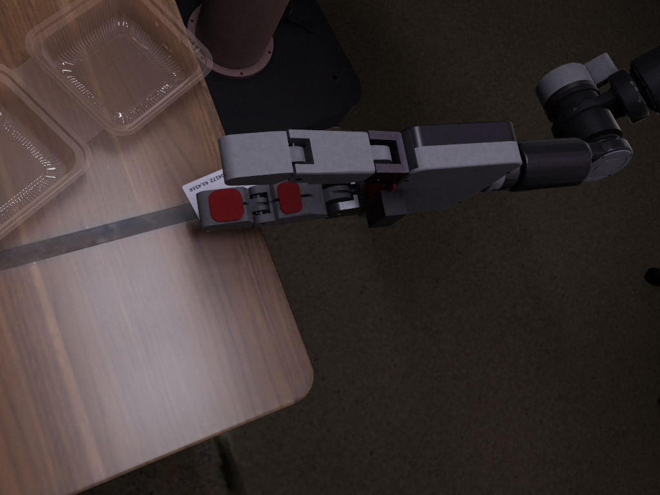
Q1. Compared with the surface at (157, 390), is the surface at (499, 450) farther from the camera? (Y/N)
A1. Y

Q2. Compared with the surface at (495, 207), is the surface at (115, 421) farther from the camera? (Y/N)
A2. N

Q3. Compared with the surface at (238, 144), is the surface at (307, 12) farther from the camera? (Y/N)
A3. Y

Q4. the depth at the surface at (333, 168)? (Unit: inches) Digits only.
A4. 20.3

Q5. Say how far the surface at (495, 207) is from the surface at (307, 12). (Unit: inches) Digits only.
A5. 30.2

